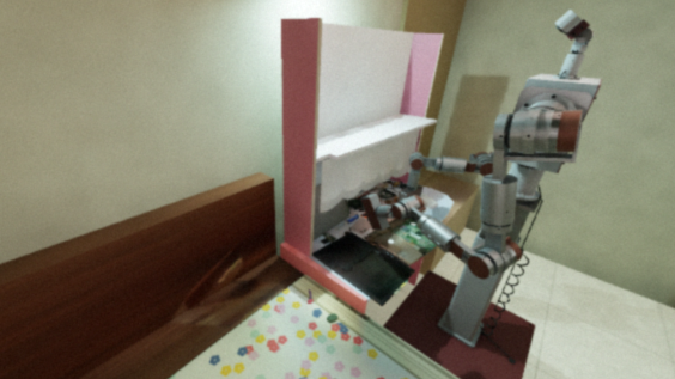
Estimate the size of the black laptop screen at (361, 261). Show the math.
Physical size ≈ 36.1 cm
Opposite edges: (334, 241), (399, 289)
Apparent size = √((399 − 334)² + (289 − 241)²) = 81 px
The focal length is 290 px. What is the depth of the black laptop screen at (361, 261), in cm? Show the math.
Depth = focal length × physical size ÷ apparent size = 290 × 36.1 ÷ 81 = 129.2 cm
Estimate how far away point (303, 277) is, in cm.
124.2
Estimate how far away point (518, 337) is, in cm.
141.9
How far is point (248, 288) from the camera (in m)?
1.18
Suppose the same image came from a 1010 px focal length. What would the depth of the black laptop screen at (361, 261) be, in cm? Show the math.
Depth = focal length × physical size ÷ apparent size = 1010 × 36.1 ÷ 81 = 450.1 cm
